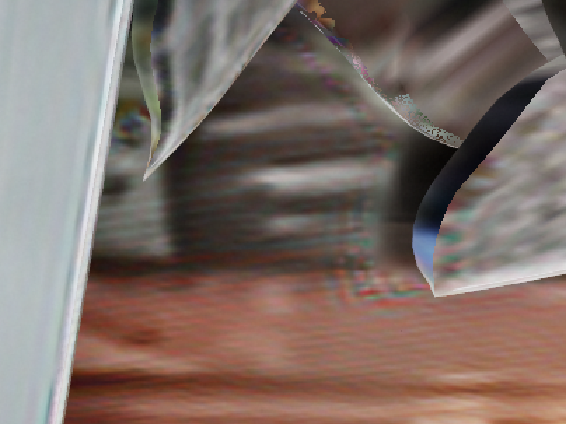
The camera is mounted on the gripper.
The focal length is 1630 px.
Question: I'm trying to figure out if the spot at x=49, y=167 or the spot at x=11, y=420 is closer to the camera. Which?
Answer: That's the spot at x=49, y=167.

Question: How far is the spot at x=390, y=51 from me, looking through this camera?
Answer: It's about 6.7 inches away.

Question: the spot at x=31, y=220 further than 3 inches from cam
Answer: Yes

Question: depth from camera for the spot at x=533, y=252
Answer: About 6.7 inches from the camera.

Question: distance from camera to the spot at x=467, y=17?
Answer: 6.5 inches, roughly.

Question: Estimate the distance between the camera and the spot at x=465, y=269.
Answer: Around 6.9 inches.

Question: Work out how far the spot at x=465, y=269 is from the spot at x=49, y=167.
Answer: It comes to 1.9 inches.

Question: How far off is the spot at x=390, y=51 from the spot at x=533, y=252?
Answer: Around 1.0 inches.

